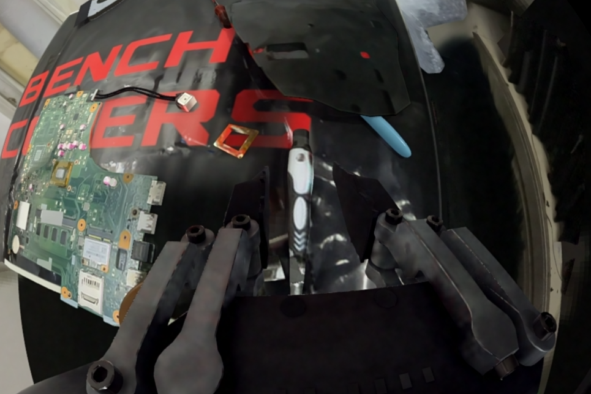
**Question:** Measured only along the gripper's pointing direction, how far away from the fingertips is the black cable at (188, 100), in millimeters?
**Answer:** 65 mm.

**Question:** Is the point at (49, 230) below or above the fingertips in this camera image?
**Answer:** Below.

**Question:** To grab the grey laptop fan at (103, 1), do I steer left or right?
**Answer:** Left.

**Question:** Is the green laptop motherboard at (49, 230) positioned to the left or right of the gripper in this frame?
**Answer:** Left.

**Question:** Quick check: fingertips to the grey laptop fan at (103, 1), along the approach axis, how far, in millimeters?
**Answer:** 230 mm.

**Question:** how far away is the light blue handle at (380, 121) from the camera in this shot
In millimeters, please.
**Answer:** 155 mm.

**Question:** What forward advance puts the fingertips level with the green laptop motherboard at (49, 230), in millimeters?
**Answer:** 5 mm.

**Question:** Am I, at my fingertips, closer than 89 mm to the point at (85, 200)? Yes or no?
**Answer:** No.

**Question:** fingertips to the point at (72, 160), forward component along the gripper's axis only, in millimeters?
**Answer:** 48 mm.

